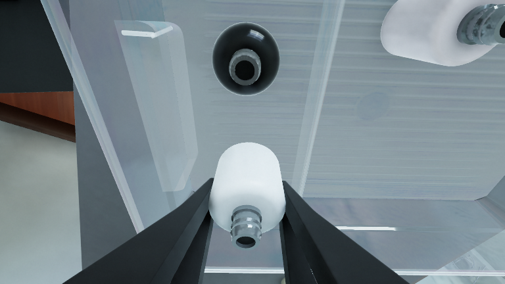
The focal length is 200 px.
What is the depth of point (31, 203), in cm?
63.1
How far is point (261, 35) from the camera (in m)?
0.082
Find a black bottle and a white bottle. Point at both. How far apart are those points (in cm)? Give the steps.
Black bottle: pixel (236, 69), depth ≈ 7.6 cm
White bottle: pixel (235, 198), depth ≈ 8.1 cm
Offset in the image plane ≈ 5.1 cm
Depth offset = 8.1 − 7.6 = 0.5 cm
Straight-line distance = √(offset in the image plane² + depth offset²) = √(5.1² + 0.5²) = 5.1 cm
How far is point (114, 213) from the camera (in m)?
0.188
